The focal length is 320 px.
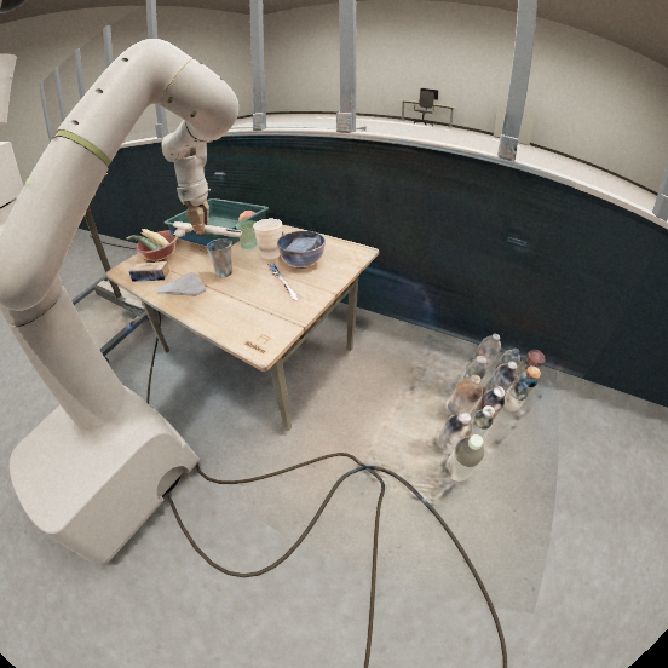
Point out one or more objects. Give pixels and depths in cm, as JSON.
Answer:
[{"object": "bottle", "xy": [470, 450], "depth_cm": 81.6}, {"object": "dark round container", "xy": [305, 260], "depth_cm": 88.4}, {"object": "white cup", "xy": [264, 240], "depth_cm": 91.9}, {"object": "grey towel", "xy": [183, 283], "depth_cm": 87.0}]

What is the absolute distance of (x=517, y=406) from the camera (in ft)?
3.435

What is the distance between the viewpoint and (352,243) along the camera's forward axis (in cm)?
106.0

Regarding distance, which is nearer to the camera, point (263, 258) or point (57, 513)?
point (57, 513)

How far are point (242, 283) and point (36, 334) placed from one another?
0.567 metres

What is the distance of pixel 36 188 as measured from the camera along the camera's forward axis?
268mm

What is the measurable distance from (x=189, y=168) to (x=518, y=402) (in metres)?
1.315

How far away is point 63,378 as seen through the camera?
0.509 metres

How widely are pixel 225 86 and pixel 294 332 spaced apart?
536 mm

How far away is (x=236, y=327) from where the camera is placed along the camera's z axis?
0.748 m

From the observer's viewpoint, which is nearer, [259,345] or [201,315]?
[259,345]

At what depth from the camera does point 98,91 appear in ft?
0.926

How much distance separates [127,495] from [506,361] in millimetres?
1332

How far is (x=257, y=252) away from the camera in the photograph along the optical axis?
1.016 meters

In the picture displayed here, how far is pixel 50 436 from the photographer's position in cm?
62.1

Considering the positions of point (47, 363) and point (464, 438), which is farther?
point (464, 438)

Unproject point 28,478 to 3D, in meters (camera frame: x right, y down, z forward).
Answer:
(-0.794, 0.402, 0.513)

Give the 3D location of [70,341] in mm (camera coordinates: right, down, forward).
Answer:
(-538, 25, 506)
